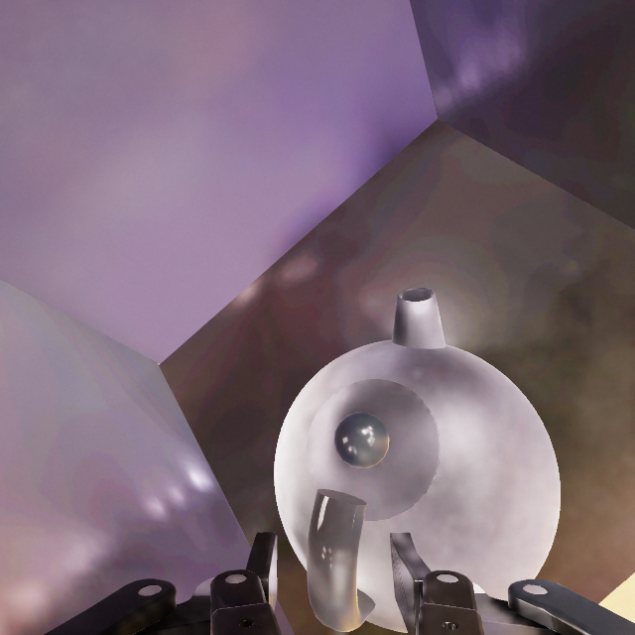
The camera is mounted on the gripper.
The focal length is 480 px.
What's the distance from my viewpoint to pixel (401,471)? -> roughly 16.8 cm
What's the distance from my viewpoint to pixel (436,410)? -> roughly 17.7 cm
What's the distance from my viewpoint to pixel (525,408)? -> roughly 19.8 cm
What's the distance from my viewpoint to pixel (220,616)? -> roughly 9.1 cm
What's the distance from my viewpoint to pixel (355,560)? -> roughly 15.4 cm
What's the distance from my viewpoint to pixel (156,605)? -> roughly 10.5 cm
